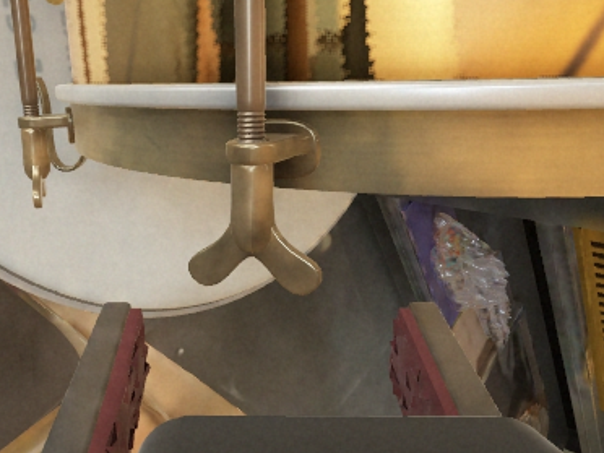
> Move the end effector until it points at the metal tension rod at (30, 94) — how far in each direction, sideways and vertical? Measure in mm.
Adjust 88 millimeters left and 18 millimeters up.
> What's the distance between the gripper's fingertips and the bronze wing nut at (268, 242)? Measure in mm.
25 millimeters away.
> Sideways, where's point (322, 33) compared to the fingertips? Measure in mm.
14 millimeters right, more or less.
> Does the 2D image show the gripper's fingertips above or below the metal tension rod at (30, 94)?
In the 2D image, the gripper's fingertips are below the metal tension rod at (30, 94).
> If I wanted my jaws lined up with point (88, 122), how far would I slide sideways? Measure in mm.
Probably 58 millimeters left.
